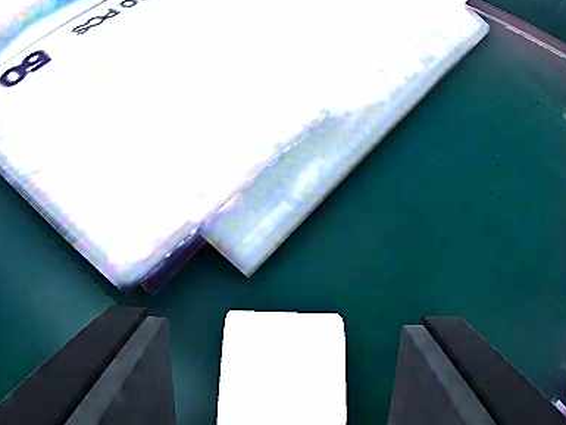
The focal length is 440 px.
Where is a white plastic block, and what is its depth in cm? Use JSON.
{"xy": [291, 408], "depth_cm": 7.6}
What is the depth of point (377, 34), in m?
0.135
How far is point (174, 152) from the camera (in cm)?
10.5
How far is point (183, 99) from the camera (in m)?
0.116
